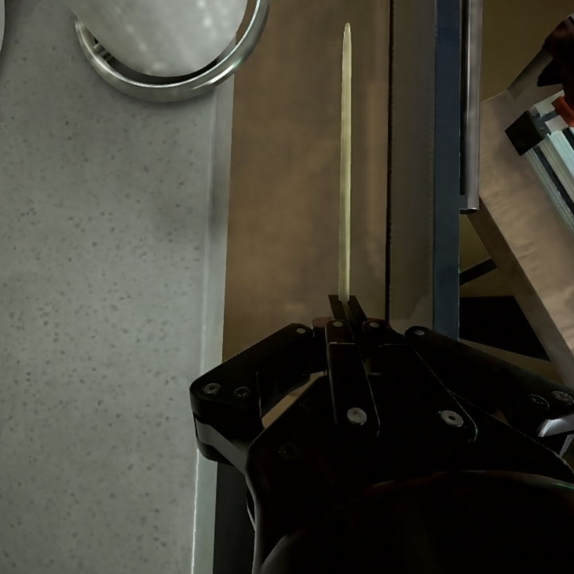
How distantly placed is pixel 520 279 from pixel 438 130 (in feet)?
0.78

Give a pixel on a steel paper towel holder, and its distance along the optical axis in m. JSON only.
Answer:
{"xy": [250, 43], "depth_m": 0.174}

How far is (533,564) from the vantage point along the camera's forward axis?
27 millimetres

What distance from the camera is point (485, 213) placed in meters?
0.33

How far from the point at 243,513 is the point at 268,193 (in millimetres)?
433

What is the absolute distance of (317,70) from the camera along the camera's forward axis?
353 millimetres

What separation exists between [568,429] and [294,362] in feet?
0.30

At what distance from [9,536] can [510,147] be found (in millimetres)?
597

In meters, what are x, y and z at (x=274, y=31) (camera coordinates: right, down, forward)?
(-0.016, -0.346, 0.363)

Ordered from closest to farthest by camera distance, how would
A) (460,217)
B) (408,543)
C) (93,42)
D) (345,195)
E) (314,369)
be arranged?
(408,543), (314,369), (345,195), (93,42), (460,217)

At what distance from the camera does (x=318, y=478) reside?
6.0 cm

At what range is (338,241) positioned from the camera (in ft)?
1.11

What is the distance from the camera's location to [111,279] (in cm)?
18.5

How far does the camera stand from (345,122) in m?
0.17

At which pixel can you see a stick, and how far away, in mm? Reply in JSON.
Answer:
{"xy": [343, 241], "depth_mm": 159}

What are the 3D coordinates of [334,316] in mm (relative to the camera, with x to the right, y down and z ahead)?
(25, 15, 138)

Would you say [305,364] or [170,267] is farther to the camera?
[170,267]

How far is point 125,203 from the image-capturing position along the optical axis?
187 millimetres

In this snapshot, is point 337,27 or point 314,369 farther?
point 337,27
